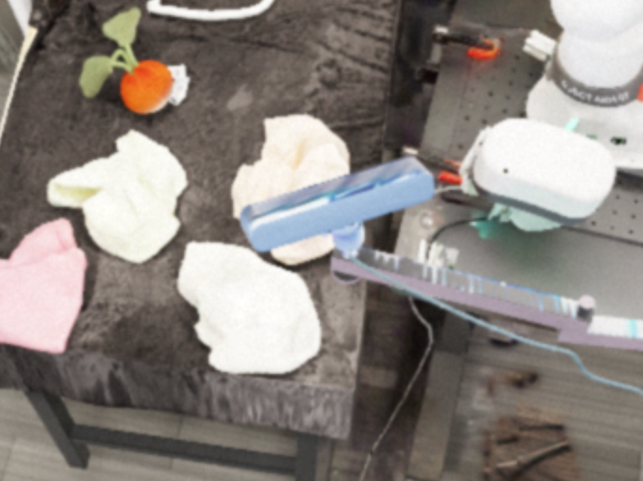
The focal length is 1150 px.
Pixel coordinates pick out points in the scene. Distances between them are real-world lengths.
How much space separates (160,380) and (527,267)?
54.5 cm

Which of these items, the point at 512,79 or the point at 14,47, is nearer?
the point at 512,79

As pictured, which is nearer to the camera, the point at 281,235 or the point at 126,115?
the point at 281,235

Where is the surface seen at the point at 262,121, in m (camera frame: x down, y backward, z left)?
(-0.185, -1.785, 0.092)

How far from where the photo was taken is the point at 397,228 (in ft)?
6.219

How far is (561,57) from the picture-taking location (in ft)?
5.221

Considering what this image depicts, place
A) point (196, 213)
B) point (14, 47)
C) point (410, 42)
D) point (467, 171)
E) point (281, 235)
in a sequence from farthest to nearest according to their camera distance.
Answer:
point (410, 42) > point (14, 47) > point (196, 213) > point (467, 171) > point (281, 235)

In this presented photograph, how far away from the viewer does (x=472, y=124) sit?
5.742 feet

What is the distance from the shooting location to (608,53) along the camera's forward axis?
4.976ft

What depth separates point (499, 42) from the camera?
1.820m

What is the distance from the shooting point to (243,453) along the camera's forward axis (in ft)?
7.291

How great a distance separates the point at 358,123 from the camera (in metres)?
1.787

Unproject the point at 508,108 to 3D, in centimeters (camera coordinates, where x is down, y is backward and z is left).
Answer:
(-19.7, -176.6, -27.6)

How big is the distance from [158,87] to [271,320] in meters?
0.428

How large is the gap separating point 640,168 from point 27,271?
873 millimetres

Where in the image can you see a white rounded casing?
(551, 185)

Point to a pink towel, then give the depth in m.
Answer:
(27, 307), 1.583 m

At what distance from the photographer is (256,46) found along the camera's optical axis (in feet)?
6.051

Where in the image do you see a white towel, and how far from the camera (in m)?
[258, 335], 1.564 m

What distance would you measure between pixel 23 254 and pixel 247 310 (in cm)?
35.0
